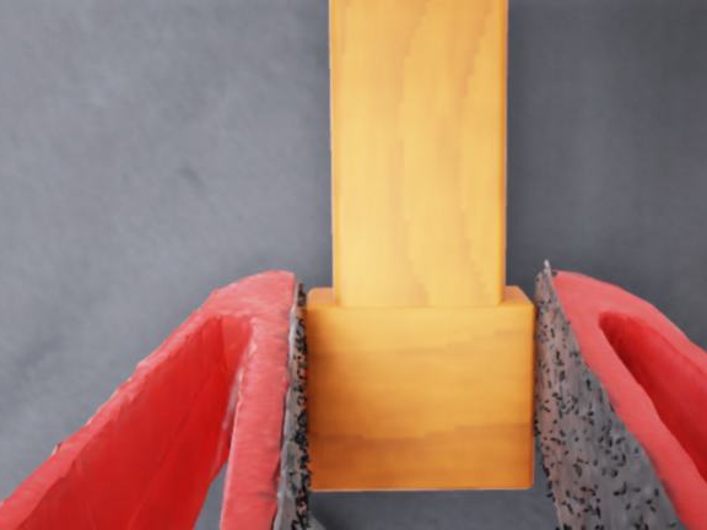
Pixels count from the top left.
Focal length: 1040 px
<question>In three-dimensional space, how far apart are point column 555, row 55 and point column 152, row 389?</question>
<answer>0.075 m</answer>
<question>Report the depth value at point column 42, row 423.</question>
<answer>0.134 m</answer>
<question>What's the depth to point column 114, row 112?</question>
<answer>0.125 m</answer>
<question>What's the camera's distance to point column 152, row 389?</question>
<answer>0.067 m</answer>
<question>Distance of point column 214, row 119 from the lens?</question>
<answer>0.125 m</answer>
